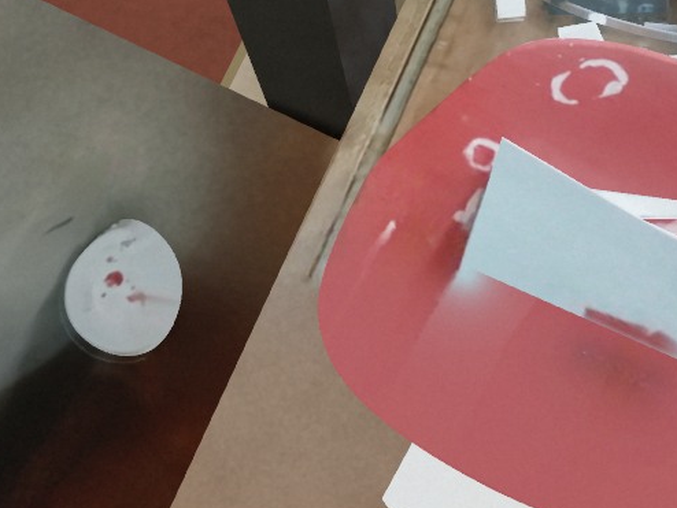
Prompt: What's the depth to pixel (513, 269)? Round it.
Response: about 84 cm

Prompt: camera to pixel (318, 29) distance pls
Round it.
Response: about 115 cm

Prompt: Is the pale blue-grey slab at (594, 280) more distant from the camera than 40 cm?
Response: yes

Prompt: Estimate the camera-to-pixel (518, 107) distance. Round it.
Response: about 90 cm

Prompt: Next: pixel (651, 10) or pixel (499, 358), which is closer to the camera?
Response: pixel (499, 358)

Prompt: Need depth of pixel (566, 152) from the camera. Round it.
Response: about 88 cm

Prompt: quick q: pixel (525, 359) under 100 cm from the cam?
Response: yes

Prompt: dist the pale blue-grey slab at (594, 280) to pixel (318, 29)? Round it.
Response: about 48 cm

